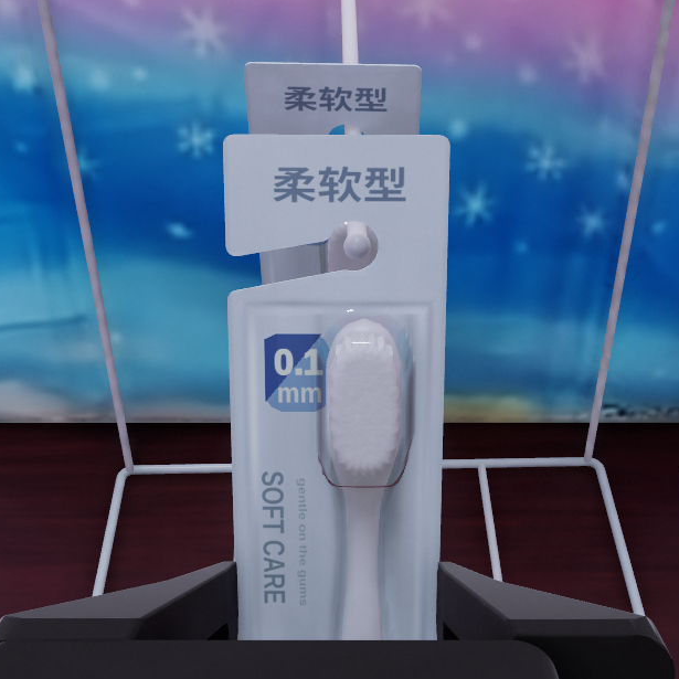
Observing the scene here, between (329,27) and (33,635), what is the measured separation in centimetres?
31.0

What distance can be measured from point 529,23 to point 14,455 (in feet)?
1.133

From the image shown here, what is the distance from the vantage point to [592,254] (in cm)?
46.5

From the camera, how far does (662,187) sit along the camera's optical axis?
433mm

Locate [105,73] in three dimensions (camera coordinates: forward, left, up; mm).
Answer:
(412, 94, 107)

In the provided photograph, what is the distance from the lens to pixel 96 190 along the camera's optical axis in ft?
1.441

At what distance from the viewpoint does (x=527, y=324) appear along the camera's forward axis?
19.95 inches

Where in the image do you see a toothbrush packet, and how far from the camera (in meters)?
[375,486], 0.183 meters

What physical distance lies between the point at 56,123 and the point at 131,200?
0.156 feet

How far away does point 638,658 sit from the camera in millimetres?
125

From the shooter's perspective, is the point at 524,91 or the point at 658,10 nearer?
the point at 658,10

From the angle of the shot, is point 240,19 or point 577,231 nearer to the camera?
point 240,19

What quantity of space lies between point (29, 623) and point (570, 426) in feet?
1.559

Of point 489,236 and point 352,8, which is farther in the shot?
point 489,236

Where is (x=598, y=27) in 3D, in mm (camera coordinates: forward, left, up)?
(400, -102, 123)

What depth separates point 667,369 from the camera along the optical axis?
20.92 inches

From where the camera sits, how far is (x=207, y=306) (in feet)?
1.598

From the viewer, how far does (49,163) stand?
0.430 m
